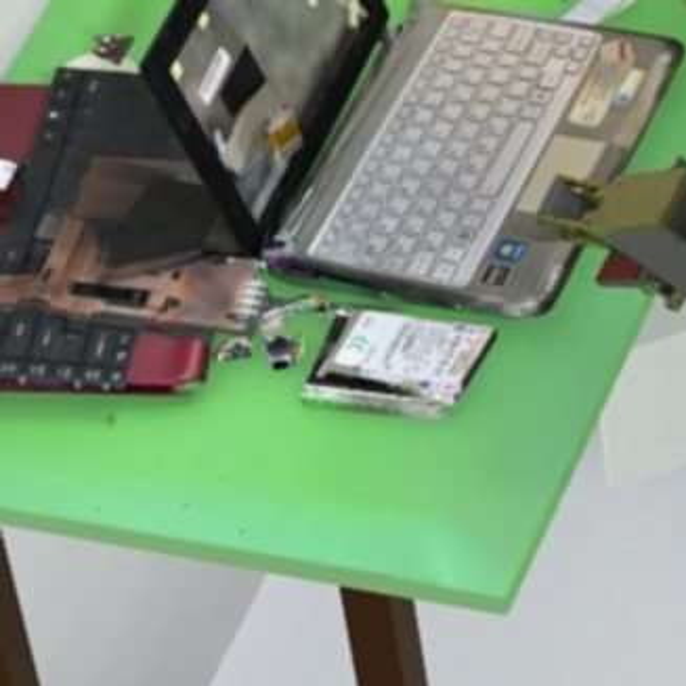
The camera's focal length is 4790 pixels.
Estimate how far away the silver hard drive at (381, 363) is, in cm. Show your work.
Actual size ≈ 10.7 cm
Edge pixels: (319, 355), (474, 377)
Size in pixels = √((474 − 319)² + (377 − 355)²) = 157 px
Depth = focal length × actual size ÷ size in pixels = 4790 × 10.7 ÷ 157 = 326.5 cm
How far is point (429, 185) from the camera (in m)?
3.211
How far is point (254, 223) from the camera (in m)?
3.169
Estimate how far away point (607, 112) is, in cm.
325.5
